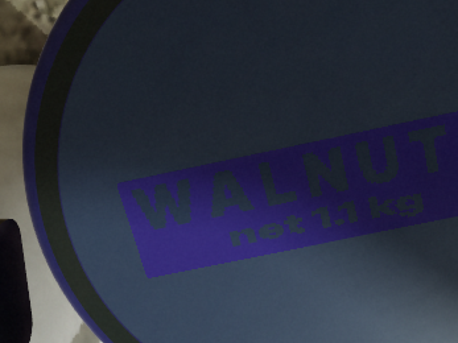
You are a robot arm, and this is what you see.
How big is the gap between the gripper tips and pixel [60, 168]? [mm]
50 mm
